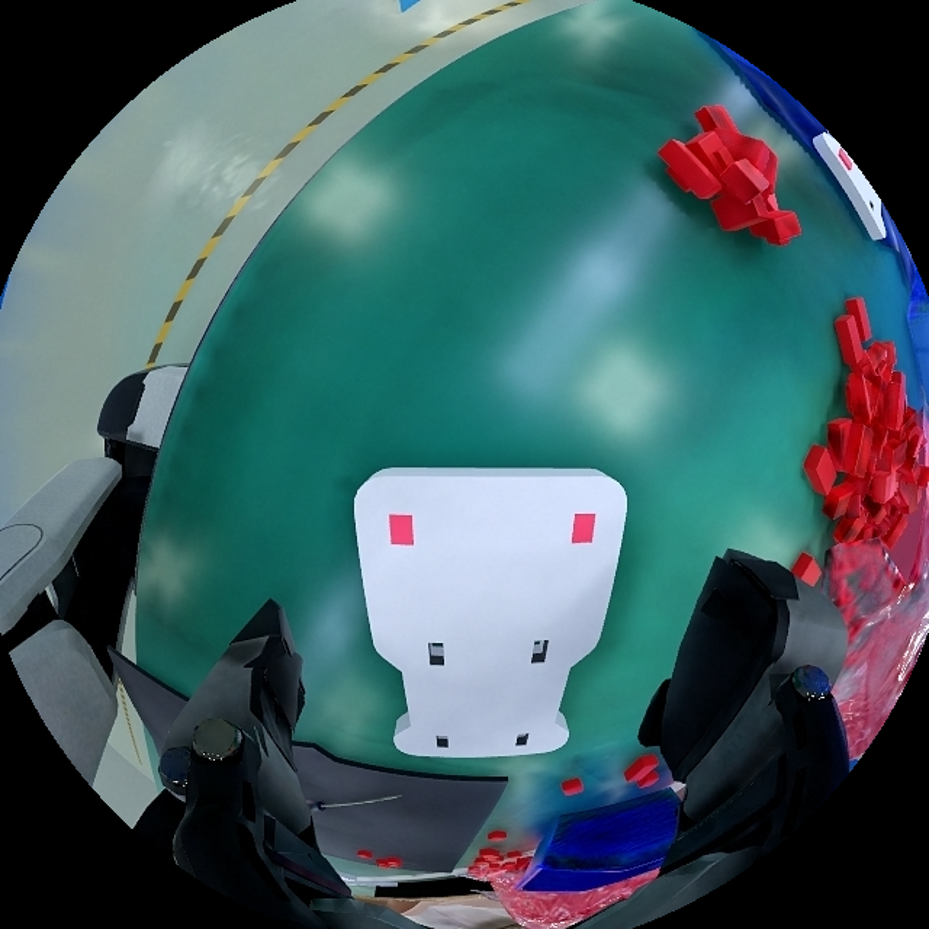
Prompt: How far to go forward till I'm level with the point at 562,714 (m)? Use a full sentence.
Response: The approach-axis offset between the TCP and the point at 562,714 is 0.012 meters.

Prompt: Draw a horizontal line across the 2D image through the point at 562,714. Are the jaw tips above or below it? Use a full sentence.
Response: The jaw tips appear above the point at 562,714 in the 2D image.

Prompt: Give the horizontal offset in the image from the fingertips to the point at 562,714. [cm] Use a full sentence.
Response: Laterally, the point at 562,714 lies away from the gripper tips by 3.3 centimeters right.

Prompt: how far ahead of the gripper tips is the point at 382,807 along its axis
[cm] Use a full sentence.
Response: The fingertips would come level with the point at 382,807 after a forward move of 0.9 centimeters.

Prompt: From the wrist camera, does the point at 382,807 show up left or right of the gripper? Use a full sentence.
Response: Relative to the end effector, the point at 382,807 falls on the left.

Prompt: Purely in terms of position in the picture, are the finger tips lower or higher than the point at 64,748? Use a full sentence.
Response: In the picture, the finger tips appear higher than the point at 64,748.

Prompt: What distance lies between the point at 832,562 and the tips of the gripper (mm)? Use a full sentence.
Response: The gap from the gripper tips to the point at 832,562 is around 178 millimeters.

